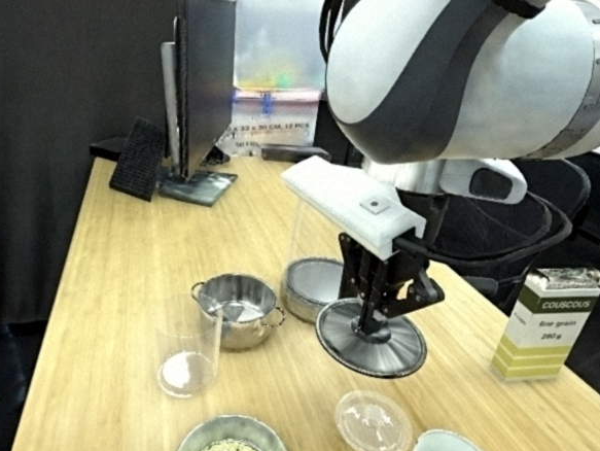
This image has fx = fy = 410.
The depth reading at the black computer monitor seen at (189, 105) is 79 cm.
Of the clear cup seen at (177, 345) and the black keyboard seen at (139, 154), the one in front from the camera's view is the clear cup.
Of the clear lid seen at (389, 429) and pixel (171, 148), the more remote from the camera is pixel (171, 148).
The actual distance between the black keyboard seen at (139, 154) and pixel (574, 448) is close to 108 cm.
